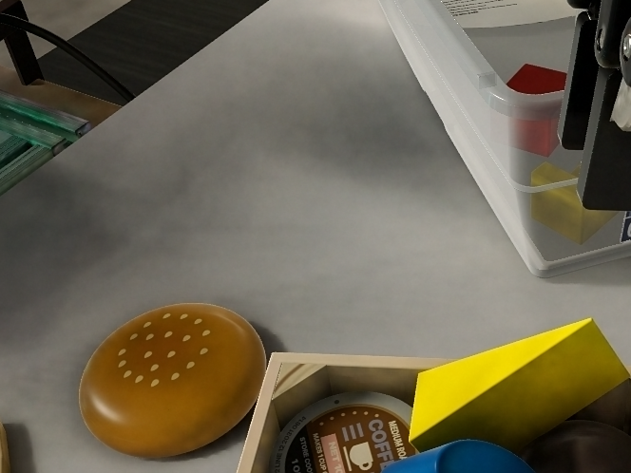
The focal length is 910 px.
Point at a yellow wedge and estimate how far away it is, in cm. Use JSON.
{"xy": [477, 395], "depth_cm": 26.5}
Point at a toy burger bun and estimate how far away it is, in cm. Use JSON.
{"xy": [181, 387], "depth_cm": 34.1}
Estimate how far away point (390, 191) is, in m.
0.450
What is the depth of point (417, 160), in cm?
46.9
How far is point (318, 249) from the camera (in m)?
0.420
